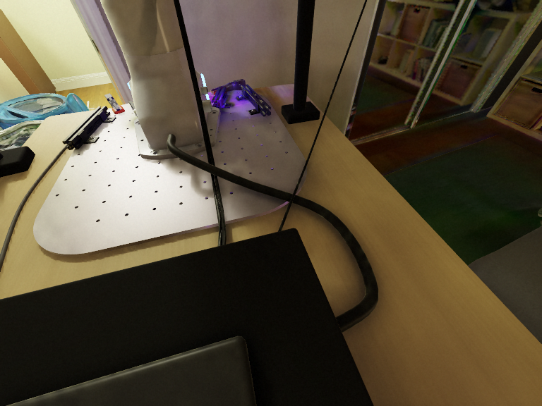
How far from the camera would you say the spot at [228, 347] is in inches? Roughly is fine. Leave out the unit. 5
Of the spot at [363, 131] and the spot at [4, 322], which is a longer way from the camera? spot at [363, 131]
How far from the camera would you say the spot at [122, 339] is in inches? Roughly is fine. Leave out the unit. 6
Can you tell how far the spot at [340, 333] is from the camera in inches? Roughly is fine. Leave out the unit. 6
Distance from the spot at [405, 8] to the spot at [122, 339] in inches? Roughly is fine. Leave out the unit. 76
